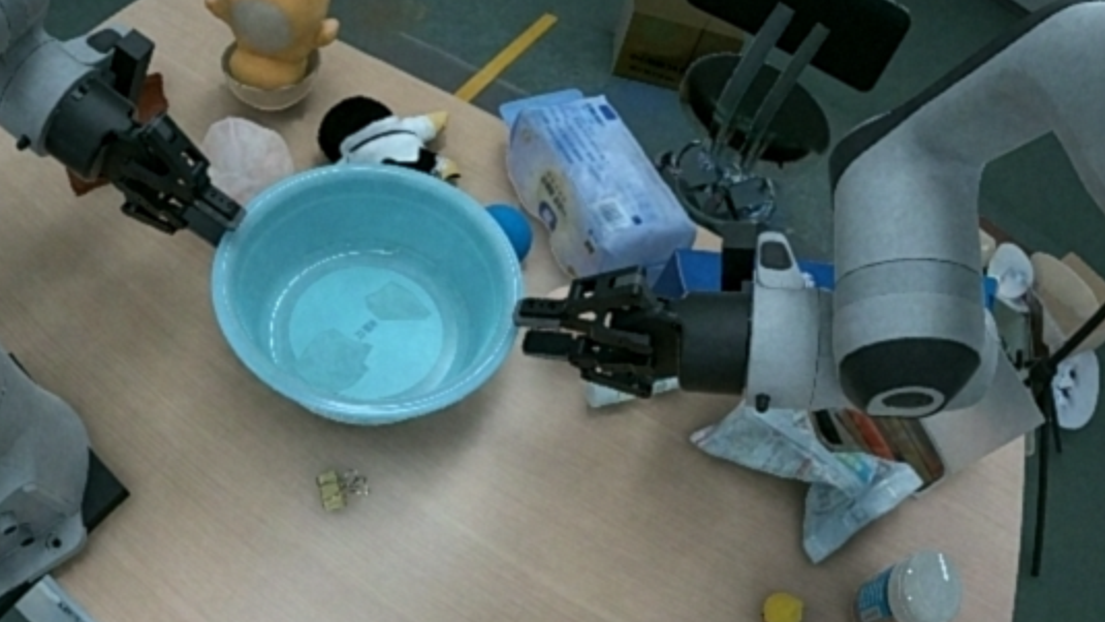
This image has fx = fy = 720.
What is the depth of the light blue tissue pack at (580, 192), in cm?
72.6
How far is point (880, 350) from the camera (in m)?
0.34
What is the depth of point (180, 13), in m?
0.88
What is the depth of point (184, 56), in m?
0.83
